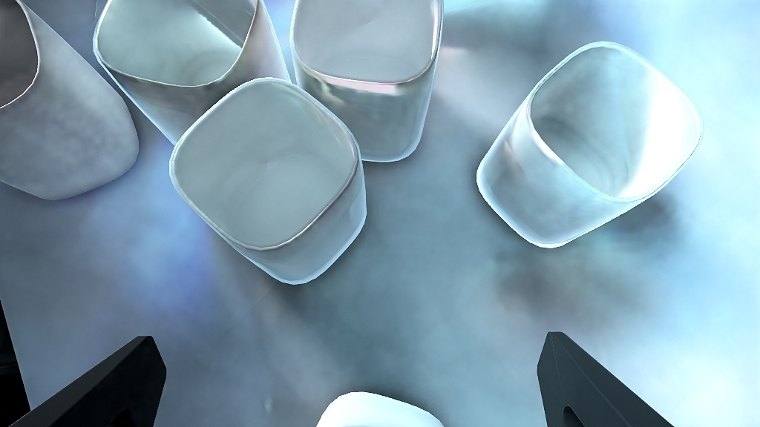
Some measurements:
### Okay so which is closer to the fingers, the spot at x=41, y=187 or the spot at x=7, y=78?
The spot at x=41, y=187

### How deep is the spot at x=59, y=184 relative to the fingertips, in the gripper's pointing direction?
15.4 cm

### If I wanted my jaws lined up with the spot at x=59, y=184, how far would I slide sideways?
Left: 17.9 cm

